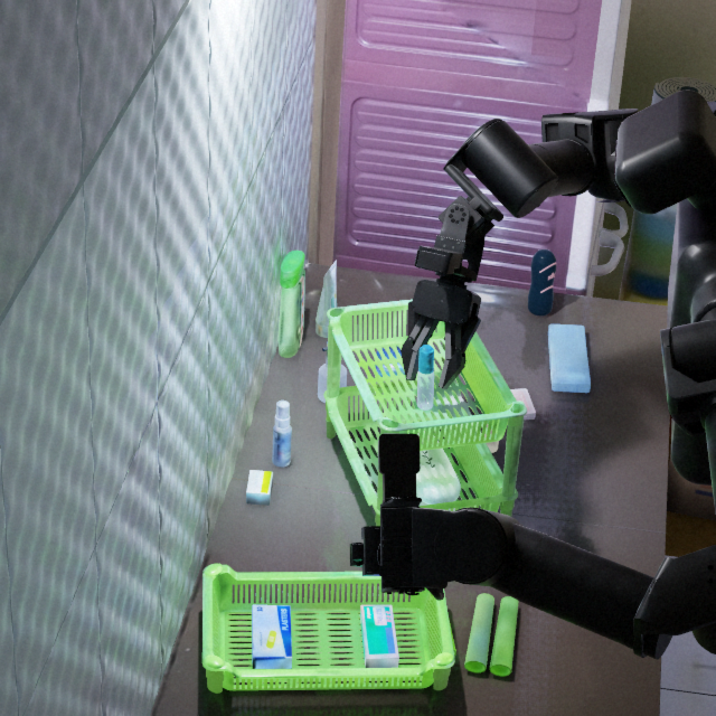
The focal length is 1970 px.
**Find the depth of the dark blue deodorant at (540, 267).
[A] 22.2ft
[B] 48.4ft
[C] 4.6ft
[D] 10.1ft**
D

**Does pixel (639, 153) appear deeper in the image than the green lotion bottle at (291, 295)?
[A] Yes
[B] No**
B

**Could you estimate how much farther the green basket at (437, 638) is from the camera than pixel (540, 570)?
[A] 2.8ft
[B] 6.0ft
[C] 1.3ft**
C

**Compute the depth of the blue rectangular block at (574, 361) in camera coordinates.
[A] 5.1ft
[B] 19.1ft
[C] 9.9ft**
C

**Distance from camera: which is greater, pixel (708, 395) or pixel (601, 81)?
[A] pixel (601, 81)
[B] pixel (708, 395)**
A

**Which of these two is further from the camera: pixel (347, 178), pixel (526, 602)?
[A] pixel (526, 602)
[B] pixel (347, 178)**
B

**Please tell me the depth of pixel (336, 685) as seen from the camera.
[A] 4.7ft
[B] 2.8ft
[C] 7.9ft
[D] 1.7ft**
C

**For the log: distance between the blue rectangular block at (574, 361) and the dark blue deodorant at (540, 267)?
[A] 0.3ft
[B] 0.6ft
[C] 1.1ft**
B

